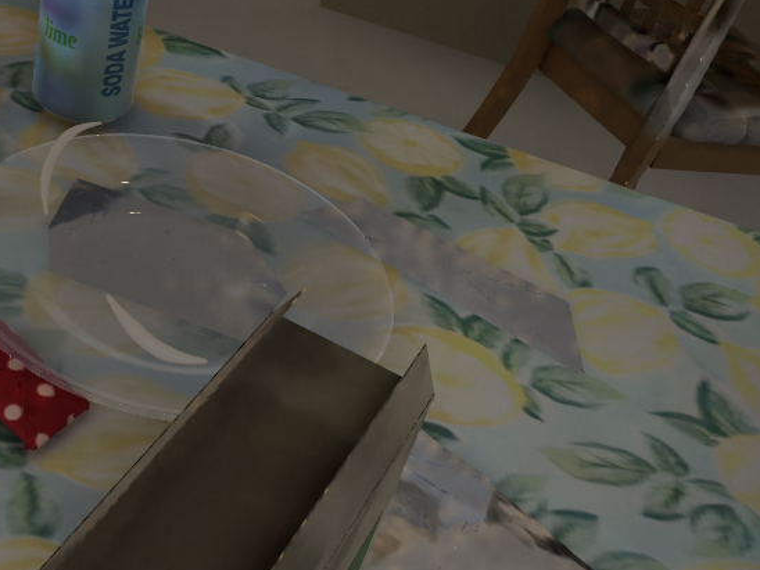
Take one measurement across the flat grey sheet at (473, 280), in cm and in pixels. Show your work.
Physical size ≈ 16.5 cm
Opposite edges: (339, 203), (576, 339)
Size in pixels = √((576 − 339)² + (339 − 203)²) = 273 px
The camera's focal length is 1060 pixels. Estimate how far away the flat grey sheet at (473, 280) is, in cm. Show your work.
Distance = focal length × physical size ÷ size in pixels = 1060 × 16.5 ÷ 273 = 64.1 cm
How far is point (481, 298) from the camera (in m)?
0.621
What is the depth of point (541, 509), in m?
0.501
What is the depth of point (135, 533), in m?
0.249
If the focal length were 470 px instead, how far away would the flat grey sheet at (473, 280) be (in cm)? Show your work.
Distance = focal length × physical size ÷ size in pixels = 470 × 16.5 ÷ 273 = 28.4 cm
